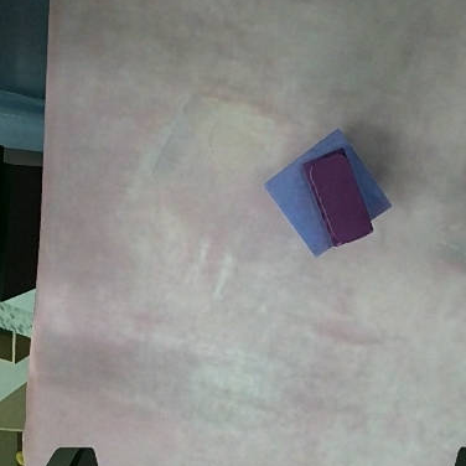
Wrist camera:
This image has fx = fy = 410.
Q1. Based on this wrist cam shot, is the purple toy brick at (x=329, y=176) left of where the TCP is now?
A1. no

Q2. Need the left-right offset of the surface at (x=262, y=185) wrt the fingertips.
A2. Probably 7 mm to the left.

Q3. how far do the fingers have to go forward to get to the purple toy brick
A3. About 189 mm, forward only.

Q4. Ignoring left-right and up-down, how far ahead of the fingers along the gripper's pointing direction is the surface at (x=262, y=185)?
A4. 296 mm ahead.

